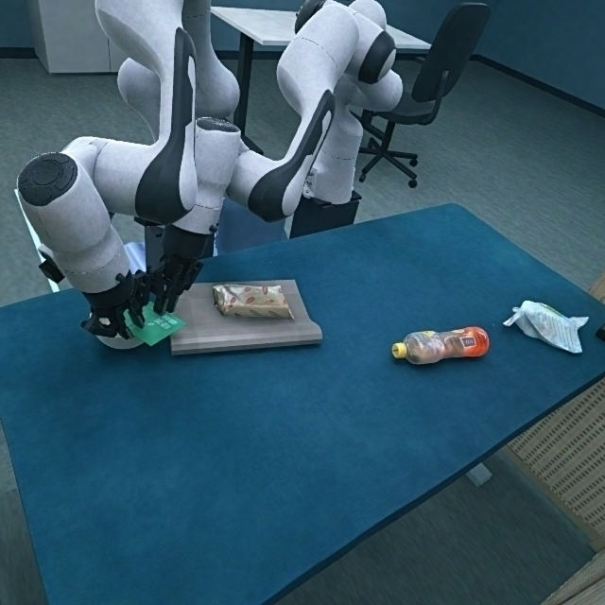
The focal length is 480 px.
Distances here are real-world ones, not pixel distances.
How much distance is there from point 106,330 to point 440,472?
606 millimetres

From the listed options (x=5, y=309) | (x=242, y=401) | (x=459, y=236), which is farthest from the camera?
(x=459, y=236)

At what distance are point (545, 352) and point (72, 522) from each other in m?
1.018

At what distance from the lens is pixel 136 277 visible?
2.548 ft

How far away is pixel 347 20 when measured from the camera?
87.2 centimetres

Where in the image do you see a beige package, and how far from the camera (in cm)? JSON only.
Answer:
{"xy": [278, 305], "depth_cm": 102.8}

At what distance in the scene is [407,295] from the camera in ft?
3.949

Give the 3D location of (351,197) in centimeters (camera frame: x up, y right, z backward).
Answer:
(33.2, 15.3, -152.5)

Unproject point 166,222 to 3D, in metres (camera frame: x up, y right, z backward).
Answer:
(0.107, -0.181, -0.647)

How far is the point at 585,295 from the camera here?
134.9 cm

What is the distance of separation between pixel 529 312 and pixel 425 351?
0.328 metres

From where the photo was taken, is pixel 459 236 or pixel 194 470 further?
pixel 459 236

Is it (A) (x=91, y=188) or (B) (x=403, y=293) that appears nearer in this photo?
(A) (x=91, y=188)

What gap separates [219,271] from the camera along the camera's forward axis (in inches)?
45.00

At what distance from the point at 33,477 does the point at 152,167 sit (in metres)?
0.484

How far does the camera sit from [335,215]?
4.949 ft

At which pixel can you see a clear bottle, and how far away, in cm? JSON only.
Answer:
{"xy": [439, 347], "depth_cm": 99.4}

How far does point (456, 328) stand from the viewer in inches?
44.87

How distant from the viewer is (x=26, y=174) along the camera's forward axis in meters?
0.552
